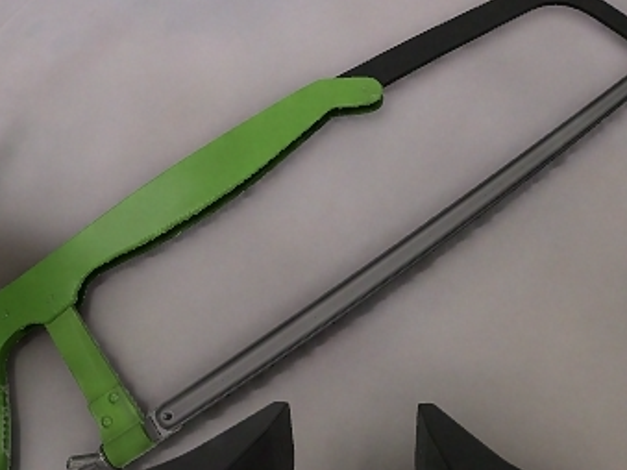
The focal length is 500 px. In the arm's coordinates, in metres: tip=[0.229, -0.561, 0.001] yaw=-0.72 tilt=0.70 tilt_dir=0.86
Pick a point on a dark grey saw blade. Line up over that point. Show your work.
Dark grey saw blade: pixel (233, 374)
Going straight down, the gripper lands at: (366, 439)
Gap right in the picture ≈ -0.047 m
Gap up in the picture ≈ 0.021 m
Picture right, in the arm's axes = (cos(yaw), sin(yaw)) = (cos(-0.72), sin(-0.72)) = (0.752, -0.659)
Picture up, in the arm's axes = (-sin(yaw), cos(yaw)) = (0.659, 0.752)
Move = gap right × picture right + gap up × picture up = -0.047 × (0.752, -0.659) + 0.021 × (0.659, 0.752) = (-0.022, 0.047) m
New position = tip + move = (0.229, -0.561) + (-0.022, 0.047) = (0.207, -0.514) m
Length of the move = √((-0.022)² + 0.047²) = 0.052 m
Lined up before the move (within 0.02 m)? 0.052 ≥ 0.02, so no
